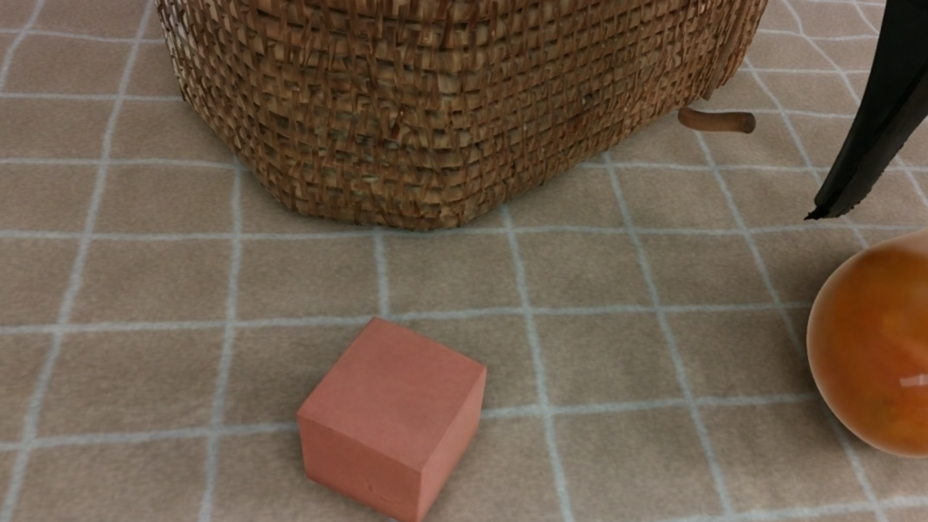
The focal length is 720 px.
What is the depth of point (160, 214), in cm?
25.0
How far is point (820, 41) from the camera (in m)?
0.398
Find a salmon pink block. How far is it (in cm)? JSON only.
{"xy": [363, 406], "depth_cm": 17.5}
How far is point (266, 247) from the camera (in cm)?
24.8
